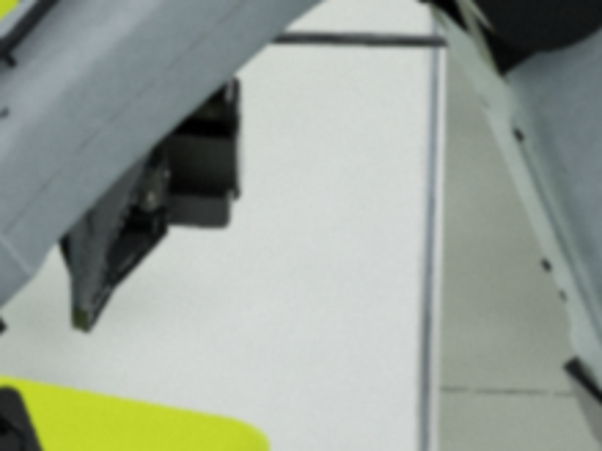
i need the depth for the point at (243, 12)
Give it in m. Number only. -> 1.62
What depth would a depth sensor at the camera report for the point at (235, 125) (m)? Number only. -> 2.03
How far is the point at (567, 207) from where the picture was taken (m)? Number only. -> 1.74
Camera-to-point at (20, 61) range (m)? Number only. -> 1.61
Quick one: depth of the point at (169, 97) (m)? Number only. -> 1.63
